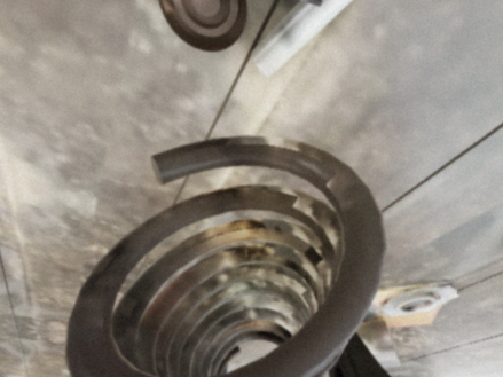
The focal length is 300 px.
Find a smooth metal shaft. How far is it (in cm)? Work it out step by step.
Location: (313, 18)
Endpoints: (292, 9), (315, 34)
Apparent size = √((315 - 292)² + (34 - 9)²) = 34 px
True size ≈ 1.8 cm
Distance = focal length × true size / apparent size = 300 × 1.8 / 34 = 15.9 cm
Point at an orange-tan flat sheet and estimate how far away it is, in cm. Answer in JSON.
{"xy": [375, 312], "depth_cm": 47.0}
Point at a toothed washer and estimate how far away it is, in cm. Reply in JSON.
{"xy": [400, 301], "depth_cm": 41.7}
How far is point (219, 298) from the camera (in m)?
0.123
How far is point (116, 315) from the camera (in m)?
0.073
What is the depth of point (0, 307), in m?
0.564
